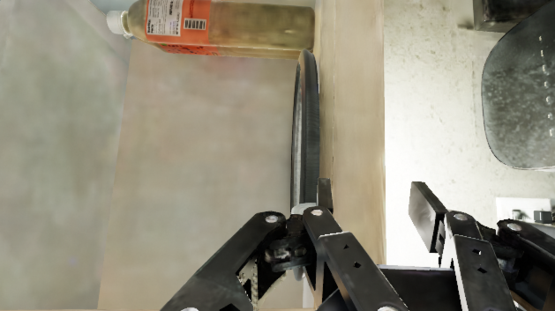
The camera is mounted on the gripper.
The left/right displacement of the dark round disc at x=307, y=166 relative to the tool tip is 4.0 centimeters left.
In the camera picture, the jaws need to travel toward the spot at x=209, y=233 by going down.
In this image, the spot at x=209, y=233 sits on the gripper's left.
From the hand's current position, the spot at x=210, y=149 is to the left.
Along the gripper's pointing direction, the dark round disc lies ahead of the fingertips by 7.5 centimeters.
Ignoring sideways offset, the spot at x=210, y=149 is ahead of the fingertips along the gripper's axis by 36.8 centimeters.
